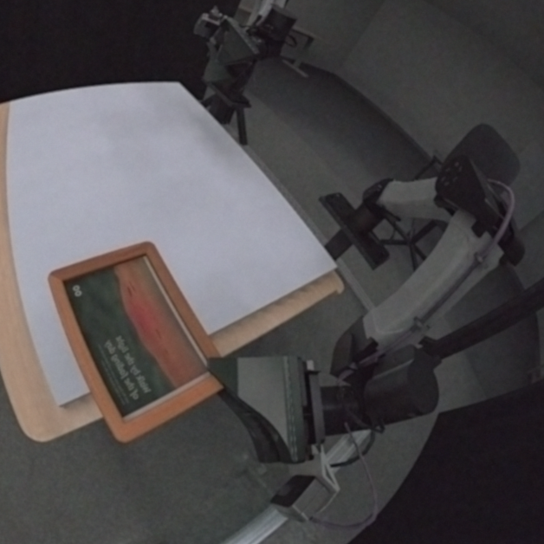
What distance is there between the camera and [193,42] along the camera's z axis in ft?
4.614

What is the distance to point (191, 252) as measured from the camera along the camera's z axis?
0.404m

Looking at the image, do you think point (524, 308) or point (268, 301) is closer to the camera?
point (268, 301)

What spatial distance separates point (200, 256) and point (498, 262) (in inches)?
15.35

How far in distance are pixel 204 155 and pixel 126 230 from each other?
264mm

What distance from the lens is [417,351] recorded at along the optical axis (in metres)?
0.249

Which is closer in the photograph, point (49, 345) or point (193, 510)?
point (49, 345)

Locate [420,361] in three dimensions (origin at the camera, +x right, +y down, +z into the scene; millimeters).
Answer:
(148, 87, 242)

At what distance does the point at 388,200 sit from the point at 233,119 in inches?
71.65

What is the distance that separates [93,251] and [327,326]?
41.82 inches

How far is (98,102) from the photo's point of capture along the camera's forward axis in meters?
0.502

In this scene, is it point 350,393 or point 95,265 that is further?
point 350,393

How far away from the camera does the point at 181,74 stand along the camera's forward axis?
1.593 meters

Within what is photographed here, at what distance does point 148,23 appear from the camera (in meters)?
1.121

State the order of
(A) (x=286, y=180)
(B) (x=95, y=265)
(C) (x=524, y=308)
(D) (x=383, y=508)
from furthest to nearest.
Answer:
(A) (x=286, y=180)
(D) (x=383, y=508)
(C) (x=524, y=308)
(B) (x=95, y=265)

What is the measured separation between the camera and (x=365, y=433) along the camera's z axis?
3.278 ft

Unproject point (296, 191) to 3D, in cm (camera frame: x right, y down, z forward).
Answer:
(15.7, -50.2, 169.5)

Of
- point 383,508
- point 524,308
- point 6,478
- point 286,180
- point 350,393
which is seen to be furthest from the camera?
point 286,180

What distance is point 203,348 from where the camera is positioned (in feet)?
0.799

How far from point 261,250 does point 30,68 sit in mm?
1630

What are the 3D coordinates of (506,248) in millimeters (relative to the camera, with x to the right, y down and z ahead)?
(246, -26, 223)

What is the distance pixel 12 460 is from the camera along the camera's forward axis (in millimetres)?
426

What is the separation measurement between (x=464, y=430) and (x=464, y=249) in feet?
4.266
